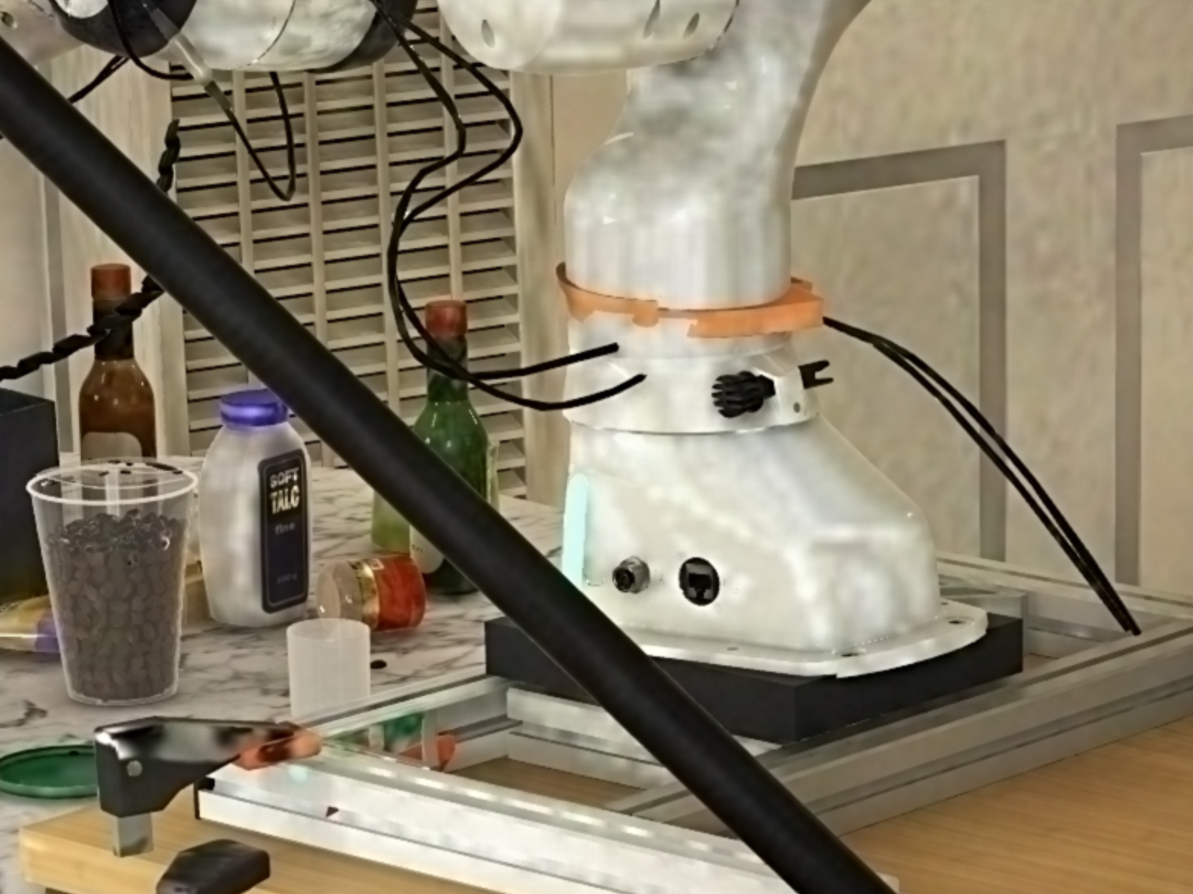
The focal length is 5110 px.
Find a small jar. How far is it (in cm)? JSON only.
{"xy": [349, 585], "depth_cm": 297.7}
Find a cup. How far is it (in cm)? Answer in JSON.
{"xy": [92, 596], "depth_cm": 283.8}
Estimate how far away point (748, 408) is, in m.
2.45
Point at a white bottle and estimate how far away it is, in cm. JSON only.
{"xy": [246, 498], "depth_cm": 300.2}
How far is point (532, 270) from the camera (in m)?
4.29
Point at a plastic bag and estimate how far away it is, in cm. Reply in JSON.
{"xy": [23, 626], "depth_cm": 296.4}
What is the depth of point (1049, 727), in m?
2.51
